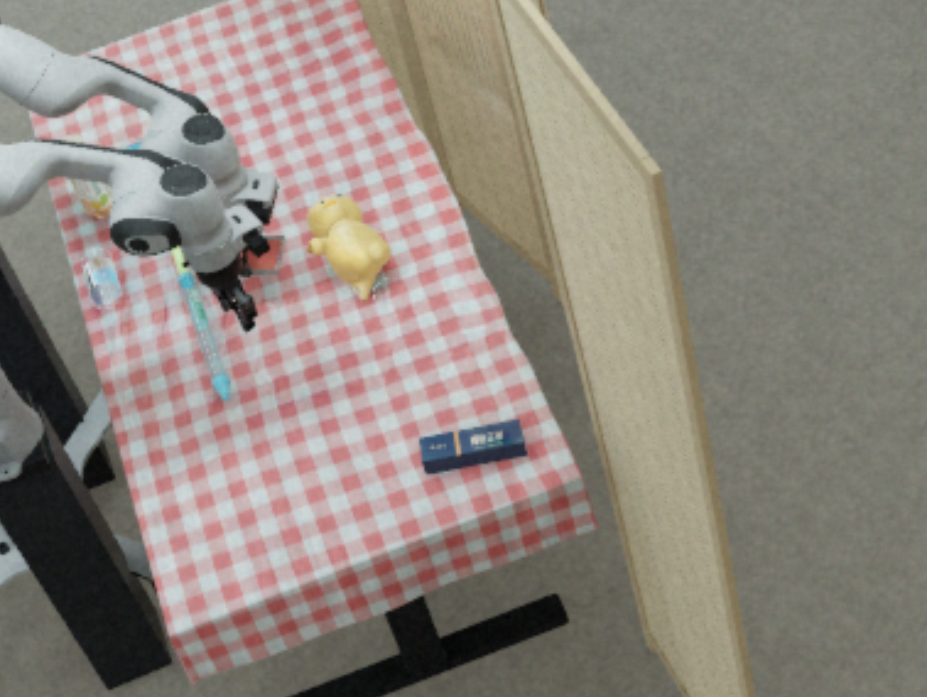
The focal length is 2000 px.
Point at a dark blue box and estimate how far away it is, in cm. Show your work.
Position in the image: (452, 455)
Opposite edges: (422, 456), (524, 437)
Apparent size = √((524 − 422)² + (456 − 437)²) = 104 px
Physical size ≈ 17.2 cm
Distance = focal length × physical size ÷ apparent size = 2000 × 17.2 ÷ 104 = 330.8 cm
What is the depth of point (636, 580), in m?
3.673
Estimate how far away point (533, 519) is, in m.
3.298
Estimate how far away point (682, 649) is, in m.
3.540
